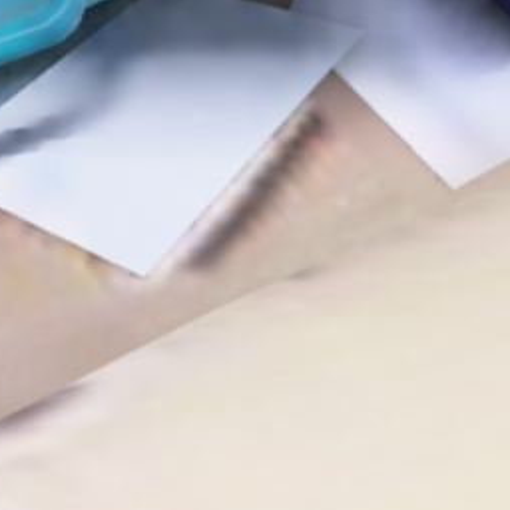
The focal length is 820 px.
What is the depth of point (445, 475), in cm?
18.7
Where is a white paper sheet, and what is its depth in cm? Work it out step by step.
Position in the image: (188, 74)
Edge pixels: (80, 44), (230, 179)
Size in the image = √((230 - 80)² + (179 - 44)²) = 202 px
Real size ≈ 7.6 cm
Distance = focal length × real size / size in the image = 820 × 7.6 / 202 = 30.9 cm
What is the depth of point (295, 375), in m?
0.202
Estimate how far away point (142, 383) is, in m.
0.201
